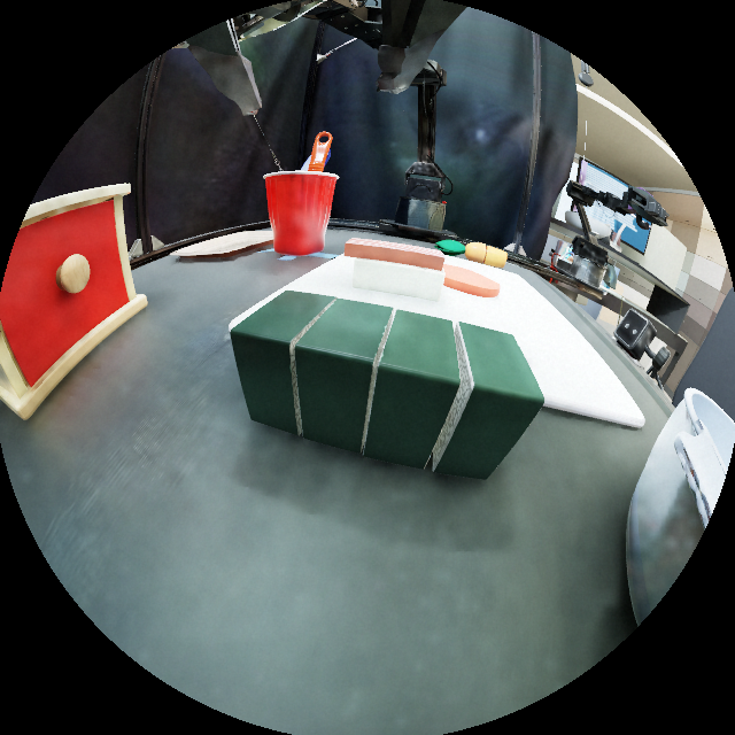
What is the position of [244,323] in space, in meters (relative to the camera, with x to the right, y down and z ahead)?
(-0.037, -0.013, 0.070)

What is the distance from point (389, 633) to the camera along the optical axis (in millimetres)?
38

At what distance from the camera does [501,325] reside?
0.559 ft

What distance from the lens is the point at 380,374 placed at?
0.060 meters

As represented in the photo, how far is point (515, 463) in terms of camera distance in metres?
0.083

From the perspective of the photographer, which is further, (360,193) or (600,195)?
(360,193)

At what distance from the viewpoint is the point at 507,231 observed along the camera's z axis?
0.679 meters

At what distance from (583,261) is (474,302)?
632mm

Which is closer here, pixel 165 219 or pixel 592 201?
pixel 165 219

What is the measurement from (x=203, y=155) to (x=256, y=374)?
607mm

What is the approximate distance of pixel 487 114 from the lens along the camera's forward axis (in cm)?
46.7

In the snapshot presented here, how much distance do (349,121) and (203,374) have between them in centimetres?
91.4

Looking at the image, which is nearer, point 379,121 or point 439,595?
point 439,595

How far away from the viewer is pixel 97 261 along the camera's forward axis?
9.9cm

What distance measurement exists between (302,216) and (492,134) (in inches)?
30.21

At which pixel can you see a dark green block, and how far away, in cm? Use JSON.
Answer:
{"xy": [424, 384], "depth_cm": 5.9}

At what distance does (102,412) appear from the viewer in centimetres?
7.4

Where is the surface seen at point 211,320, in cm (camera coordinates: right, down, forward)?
(-10.4, -3.1, 14.9)
